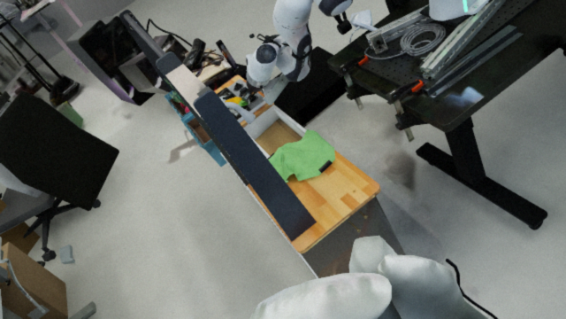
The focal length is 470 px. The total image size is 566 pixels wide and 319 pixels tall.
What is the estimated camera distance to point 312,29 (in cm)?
345.9

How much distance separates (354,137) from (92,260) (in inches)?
64.06

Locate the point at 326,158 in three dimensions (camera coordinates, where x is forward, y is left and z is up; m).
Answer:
(1.486, -0.138, 0.004)

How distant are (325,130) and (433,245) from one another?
0.976 meters

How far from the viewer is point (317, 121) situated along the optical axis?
2.645 meters

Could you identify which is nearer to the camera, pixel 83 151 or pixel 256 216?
pixel 256 216

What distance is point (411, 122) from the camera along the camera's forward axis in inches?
52.61

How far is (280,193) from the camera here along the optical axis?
1220mm

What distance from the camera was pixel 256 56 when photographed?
160.0 cm

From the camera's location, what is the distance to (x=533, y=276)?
5.011 feet

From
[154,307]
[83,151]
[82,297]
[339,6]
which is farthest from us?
[83,151]

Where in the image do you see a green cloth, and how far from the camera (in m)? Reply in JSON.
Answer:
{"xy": [312, 145], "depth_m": 1.556}

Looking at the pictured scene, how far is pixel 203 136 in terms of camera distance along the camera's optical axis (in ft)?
5.624

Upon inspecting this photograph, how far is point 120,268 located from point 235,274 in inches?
30.35

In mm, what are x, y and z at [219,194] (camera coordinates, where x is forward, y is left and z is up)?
(2585, 346, -191)

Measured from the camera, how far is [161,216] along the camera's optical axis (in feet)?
8.821

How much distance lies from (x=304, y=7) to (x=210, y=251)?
1.359 metres

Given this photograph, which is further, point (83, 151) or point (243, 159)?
point (83, 151)
